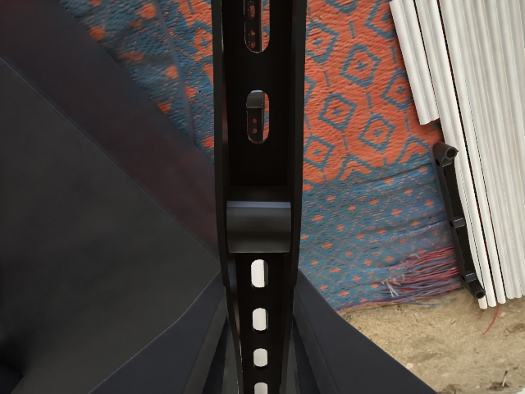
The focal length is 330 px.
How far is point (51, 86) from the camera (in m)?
0.268
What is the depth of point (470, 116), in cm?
48.8
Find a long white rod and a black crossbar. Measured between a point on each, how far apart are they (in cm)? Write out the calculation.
Long white rod: pixel (444, 67), depth ≈ 46.1 cm
Black crossbar: pixel (260, 181), depth ≈ 9.2 cm
Offset in the image plane ≈ 31.4 cm
Depth offset = 46.1 - 9.2 = 36.9 cm
Straight-line distance = √(offset in the image plane² + depth offset²) = √(31.4² + 36.9²) = 48.5 cm
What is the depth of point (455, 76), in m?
0.469
